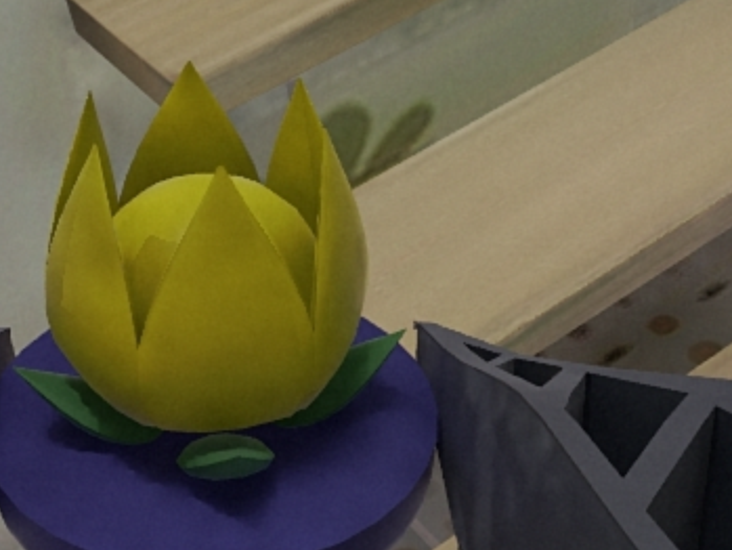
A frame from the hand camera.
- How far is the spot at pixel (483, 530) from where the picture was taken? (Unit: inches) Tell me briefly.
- Depth: 3.4in.
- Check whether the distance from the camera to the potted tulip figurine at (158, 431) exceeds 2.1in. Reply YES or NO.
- YES
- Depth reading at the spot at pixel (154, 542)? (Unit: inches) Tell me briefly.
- Looks like 3.5in.
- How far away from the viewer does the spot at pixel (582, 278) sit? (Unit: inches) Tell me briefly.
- Estimated at 9.1in.
